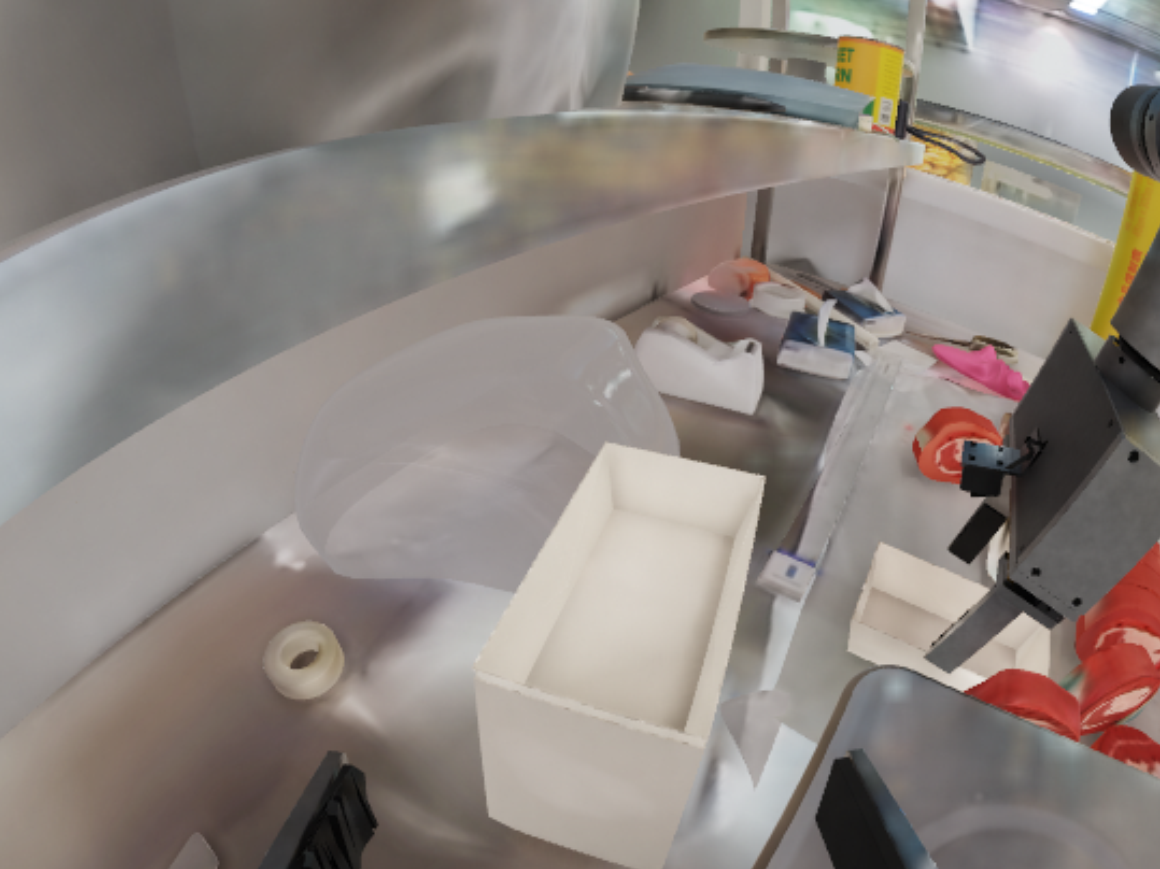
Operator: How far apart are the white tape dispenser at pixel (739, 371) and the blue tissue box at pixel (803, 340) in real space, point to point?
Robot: The distance is about 14.9 centimetres.
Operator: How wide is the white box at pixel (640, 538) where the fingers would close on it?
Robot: I'd put it at 8.3 centimetres.
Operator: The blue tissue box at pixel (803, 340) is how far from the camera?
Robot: Around 64.0 centimetres.
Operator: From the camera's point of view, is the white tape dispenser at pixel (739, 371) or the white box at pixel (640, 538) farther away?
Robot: the white tape dispenser
